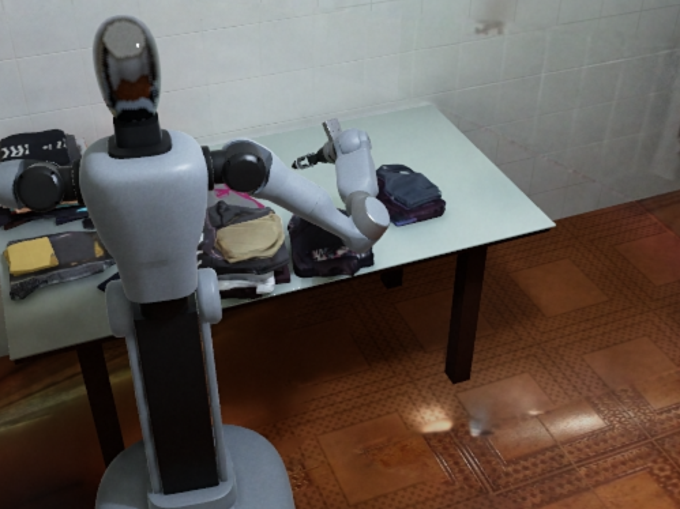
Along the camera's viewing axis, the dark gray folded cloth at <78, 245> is 2.57 m out.
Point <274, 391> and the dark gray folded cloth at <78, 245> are 0.94 m apart.
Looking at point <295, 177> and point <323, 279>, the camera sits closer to point <295, 177>.
